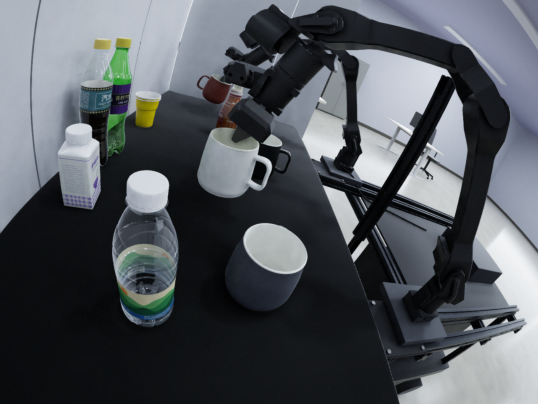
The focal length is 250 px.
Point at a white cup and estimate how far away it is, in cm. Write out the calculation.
Pixel: (220, 164)
Opposite edges: (202, 154), (268, 176)
Span in pixels = √((268 - 202)² + (176 - 154)²) = 70 px
Actual span ≈ 11.2 cm
Distance from the camera = focal length × actual span / span in pixels = 250 × 11.2 / 70 = 40.0 cm
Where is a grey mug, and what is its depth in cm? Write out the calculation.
Pixel: (272, 251)
Opposite edges: (245, 307), (285, 227)
Span in pixels = √((285 - 245)² + (307 - 227)²) = 89 px
Actual span ≈ 11.2 cm
Distance from the camera = focal length × actual span / span in pixels = 250 × 11.2 / 89 = 31.5 cm
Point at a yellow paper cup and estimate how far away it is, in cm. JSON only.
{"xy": [149, 111], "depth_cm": 58.8}
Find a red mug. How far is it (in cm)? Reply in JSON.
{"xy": [215, 91], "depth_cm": 80.0}
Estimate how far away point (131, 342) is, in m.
0.21
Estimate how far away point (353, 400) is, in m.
0.23
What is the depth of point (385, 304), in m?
0.43
